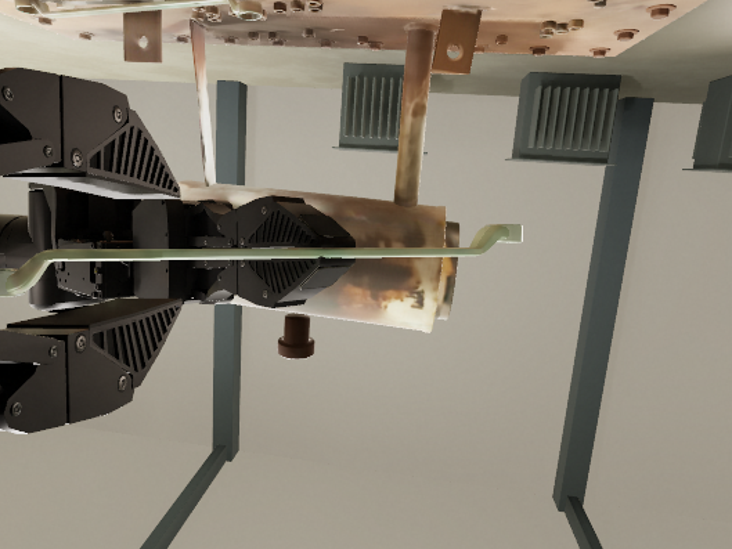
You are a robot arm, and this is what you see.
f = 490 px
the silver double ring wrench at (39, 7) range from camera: 20.5 inches.
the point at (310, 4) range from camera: 18.9 inches.
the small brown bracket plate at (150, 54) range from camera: 21.0 inches.
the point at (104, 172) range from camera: 5.6 inches.
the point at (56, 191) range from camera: 15.8 inches.
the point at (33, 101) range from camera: 4.4 inches.
